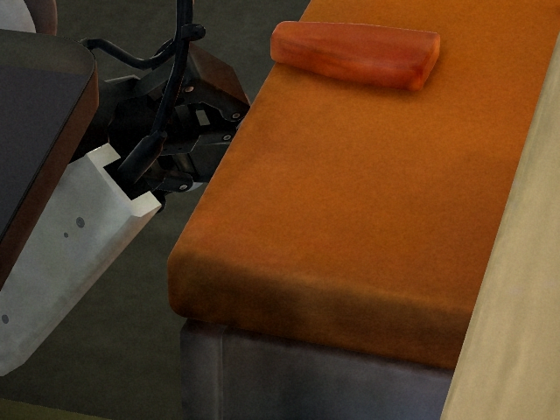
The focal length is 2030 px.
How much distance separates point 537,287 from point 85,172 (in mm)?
401

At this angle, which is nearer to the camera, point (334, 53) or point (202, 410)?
point (202, 410)

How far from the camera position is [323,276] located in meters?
0.89

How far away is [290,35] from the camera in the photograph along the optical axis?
1033mm

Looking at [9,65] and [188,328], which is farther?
[188,328]

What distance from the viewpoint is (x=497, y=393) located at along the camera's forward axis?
1.620ft

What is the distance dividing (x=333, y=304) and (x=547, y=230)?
13.64 inches

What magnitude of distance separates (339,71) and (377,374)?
0.19 m

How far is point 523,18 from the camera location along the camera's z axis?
1.07 metres

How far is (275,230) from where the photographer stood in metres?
0.92

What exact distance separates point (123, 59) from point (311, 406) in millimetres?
180

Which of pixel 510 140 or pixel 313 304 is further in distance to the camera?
pixel 510 140

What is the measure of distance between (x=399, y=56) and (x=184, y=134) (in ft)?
0.38

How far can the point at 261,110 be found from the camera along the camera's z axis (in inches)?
39.39

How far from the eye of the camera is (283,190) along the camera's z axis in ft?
3.10

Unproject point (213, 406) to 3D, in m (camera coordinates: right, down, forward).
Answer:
(-0.031, 0.092, 0.945)

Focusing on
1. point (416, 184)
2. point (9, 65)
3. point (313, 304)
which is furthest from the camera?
point (416, 184)

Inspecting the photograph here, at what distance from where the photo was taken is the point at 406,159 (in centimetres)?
96.6

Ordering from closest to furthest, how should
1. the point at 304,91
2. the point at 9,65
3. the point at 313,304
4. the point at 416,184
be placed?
1. the point at 9,65
2. the point at 313,304
3. the point at 416,184
4. the point at 304,91

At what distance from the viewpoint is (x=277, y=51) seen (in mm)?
1034

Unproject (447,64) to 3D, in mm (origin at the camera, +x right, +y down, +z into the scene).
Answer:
(86, -74, 1037)

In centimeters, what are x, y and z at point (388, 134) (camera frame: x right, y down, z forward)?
(5.3, -3.7, 98.4)

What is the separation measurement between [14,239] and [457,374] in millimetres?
186
